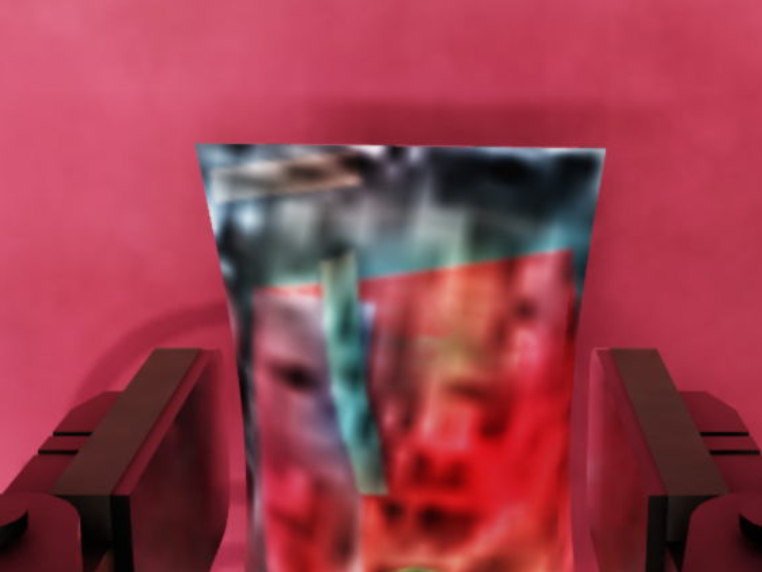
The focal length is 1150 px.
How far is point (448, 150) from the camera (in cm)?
11.9
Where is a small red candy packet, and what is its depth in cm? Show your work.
Pixel: (389, 504)
Opposite edges: (239, 379), (572, 379)
Span in pixels = 572 − 239 = 333 px
Physical span ≈ 3.6 cm
Depth = focal length × physical span ÷ span in pixels = 1150 × 3.6 ÷ 333 = 12.4 cm
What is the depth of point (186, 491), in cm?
11.1
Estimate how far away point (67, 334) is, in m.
0.156
